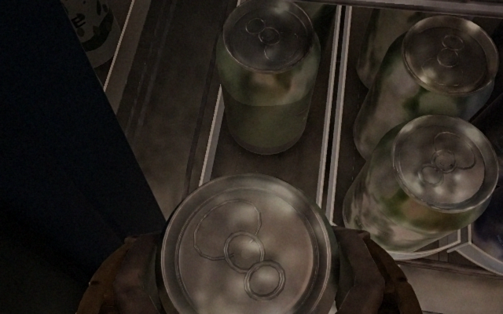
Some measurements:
wrist-cam TCP alignment to the green can located at 455,159 (m) = 0.11 to the right, 0.02 up
tool tip to the green can located at 455,159 along axis (m) = 0.04
